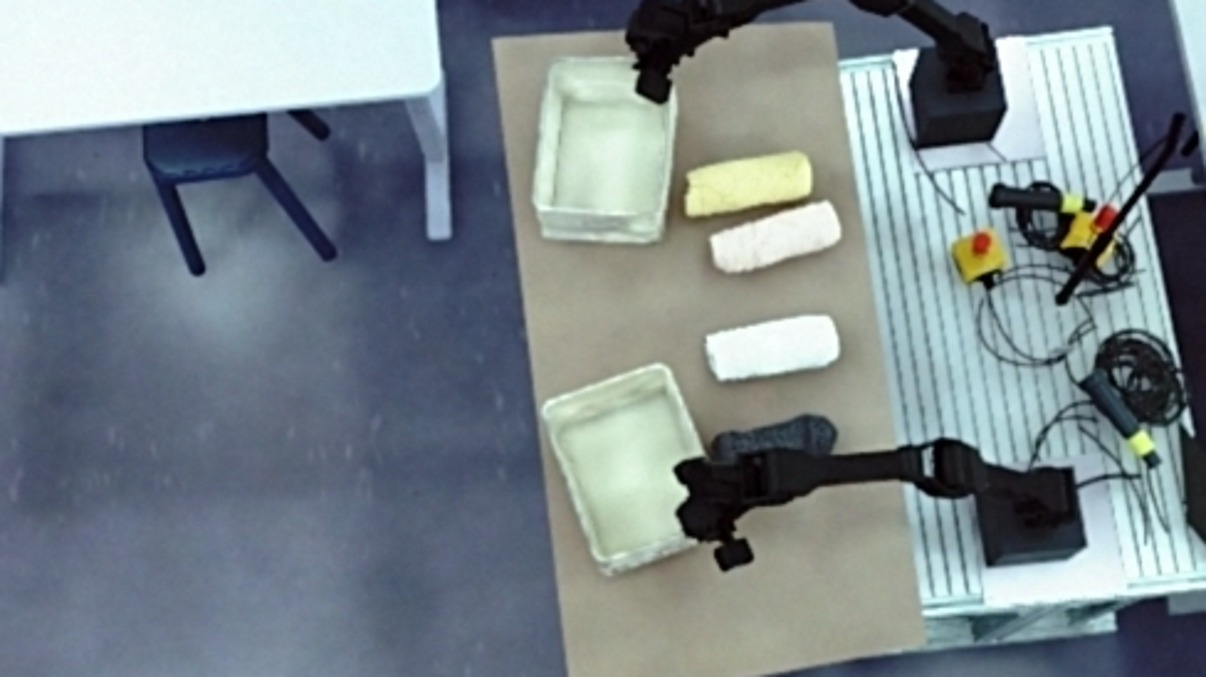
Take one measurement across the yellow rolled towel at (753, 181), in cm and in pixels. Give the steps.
Physical size ~ 21.0 cm
Edges: (689, 193), (810, 172)
Size in pixels = sqrt((810 - 689)**2 + (193 - 172)**2) = 123 px
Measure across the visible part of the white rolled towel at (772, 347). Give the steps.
Physical size ~ 21.7 cm
Edges: (709, 358), (837, 337)
Size in pixels = sqrt((837 - 709)**2 + (358 - 337)**2) = 130 px
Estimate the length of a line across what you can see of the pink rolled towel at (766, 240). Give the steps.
Physical size ~ 21.9 cm
Edges: (714, 256), (837, 220)
Size in pixels = sqrt((837 - 714)**2 + (256 - 220)**2) = 128 px
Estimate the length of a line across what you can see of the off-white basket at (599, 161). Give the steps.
Physical size ~ 31.5 cm
Edges: (596, 239), (613, 57)
Size in pixels = sqrt((613 - 596)**2 + (239 - 57)**2) = 183 px
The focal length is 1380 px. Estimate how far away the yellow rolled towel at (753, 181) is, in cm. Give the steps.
Distance from the camera = focal length * physical size / size in pixels = 1380 * 21.0 / 123 = 235.6 cm
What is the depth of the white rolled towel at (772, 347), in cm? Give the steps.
Distance from the camera = focal length * physical size / size in pixels = 1380 * 21.7 / 130 = 230.4 cm
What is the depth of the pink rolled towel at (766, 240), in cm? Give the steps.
Distance from the camera = focal length * physical size / size in pixels = 1380 * 21.9 / 128 = 236.1 cm
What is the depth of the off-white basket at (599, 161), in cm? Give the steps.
Distance from the camera = focal length * physical size / size in pixels = 1380 * 31.5 / 183 = 237.5 cm
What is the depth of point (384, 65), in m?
2.600
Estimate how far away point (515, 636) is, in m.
3.240
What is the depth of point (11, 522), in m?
3.409
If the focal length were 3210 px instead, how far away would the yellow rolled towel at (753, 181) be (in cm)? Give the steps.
Distance from the camera = focal length * physical size / size in pixels = 3210 * 21.0 / 123 = 548.0 cm
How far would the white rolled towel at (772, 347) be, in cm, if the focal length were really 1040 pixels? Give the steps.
Distance from the camera = focal length * physical size / size in pixels = 1040 * 21.7 / 130 = 173.6 cm
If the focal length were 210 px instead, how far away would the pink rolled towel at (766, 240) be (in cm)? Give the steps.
Distance from the camera = focal length * physical size / size in pixels = 210 * 21.9 / 128 = 35.9 cm
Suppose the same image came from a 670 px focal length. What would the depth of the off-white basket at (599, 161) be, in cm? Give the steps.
Distance from the camera = focal length * physical size / size in pixels = 670 * 31.5 / 183 = 115.3 cm
